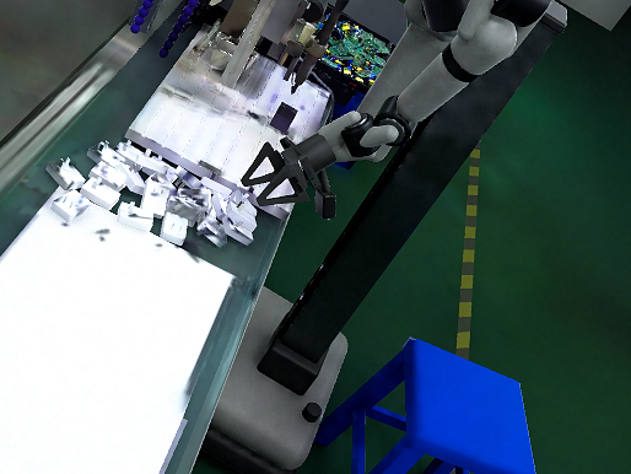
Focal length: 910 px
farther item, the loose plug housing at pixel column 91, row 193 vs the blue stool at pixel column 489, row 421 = blue stool
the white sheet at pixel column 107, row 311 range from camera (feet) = 4.1
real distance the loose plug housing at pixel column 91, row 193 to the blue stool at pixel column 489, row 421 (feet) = 3.4
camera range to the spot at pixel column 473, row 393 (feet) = 6.6
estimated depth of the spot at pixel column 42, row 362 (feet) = 3.8
